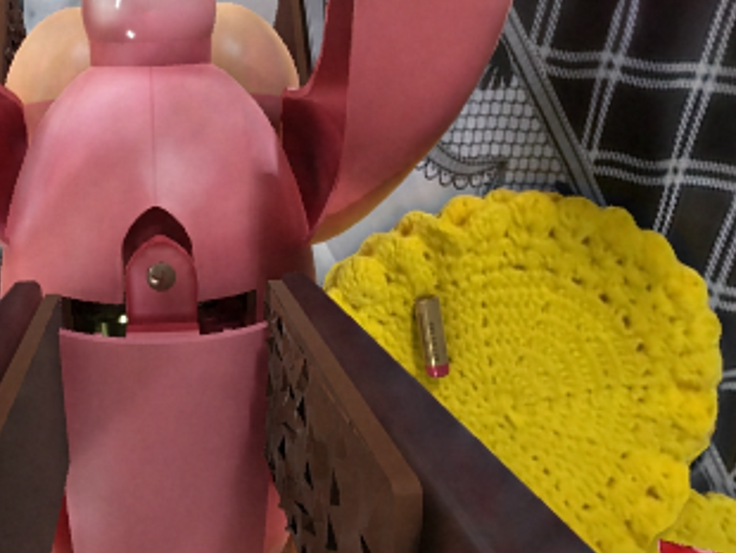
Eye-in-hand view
[INFO] the pink curved panel at (150, 516) depth value: 80 mm
[INFO] farther from viewpoint point (338, 492) vs point (328, 53): point (328, 53)
[INFO] the pink animal toy at (62, 191) range from camera: 82 mm
[INFO] closer: point (157, 274) or point (480, 499): point (480, 499)
[INFO] d(the pink animal toy at (62, 191), point (328, 53)): 42 mm
[INFO] point (642, 395) distance from viewpoint: 452 mm
